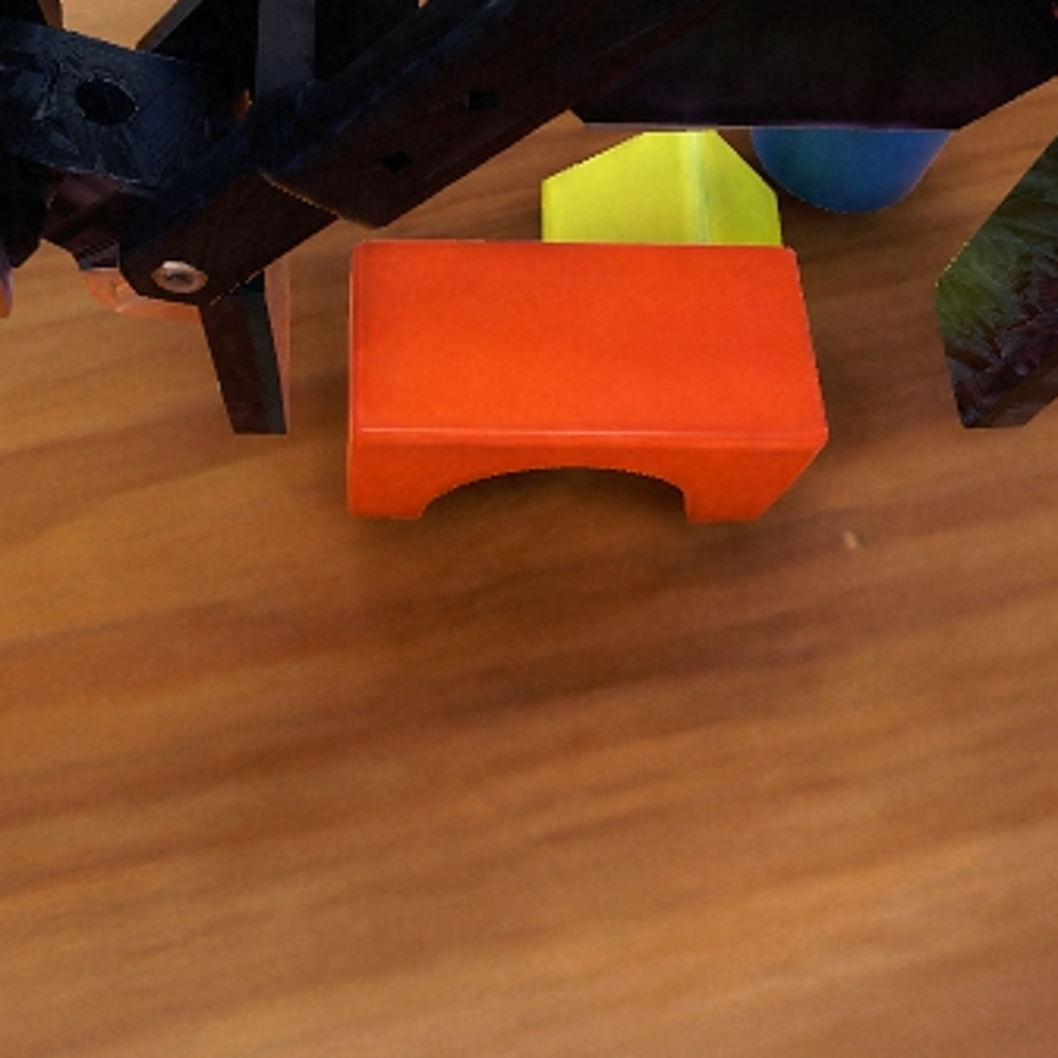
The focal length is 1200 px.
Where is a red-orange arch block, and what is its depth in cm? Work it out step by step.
Position in the image: (697, 357)
Edges: (349, 378), (818, 383)
Size in pixels = sqrt((818 - 349)^2 + (383 - 378)^2) = 469 px
Actual size: about 6.0 cm
Distance = focal length * actual size / size in pixels = 1200 * 6.0 / 469 = 15.4 cm
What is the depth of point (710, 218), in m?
0.175
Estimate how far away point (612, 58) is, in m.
0.079
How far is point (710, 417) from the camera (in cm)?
15.0
